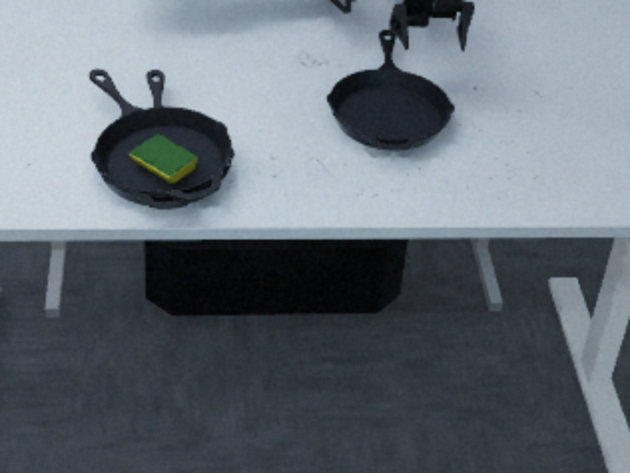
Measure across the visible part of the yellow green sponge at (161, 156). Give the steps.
Real span ≈ 9.3 cm
Opposite edges: (141, 145), (188, 171)
Span in the image = √((188 - 141)² + (171 - 145)²) = 54 px
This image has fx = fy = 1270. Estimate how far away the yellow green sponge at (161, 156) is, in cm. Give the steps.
Depth = focal length · real span / span in the image = 1270 · 9.3 / 54 = 218.7 cm
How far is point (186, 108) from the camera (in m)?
2.17
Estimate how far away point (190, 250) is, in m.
2.84
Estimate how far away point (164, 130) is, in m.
2.18
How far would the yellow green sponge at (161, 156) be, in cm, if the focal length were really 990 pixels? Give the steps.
Depth = focal length · real span / span in the image = 990 · 9.3 / 54 = 170.5 cm
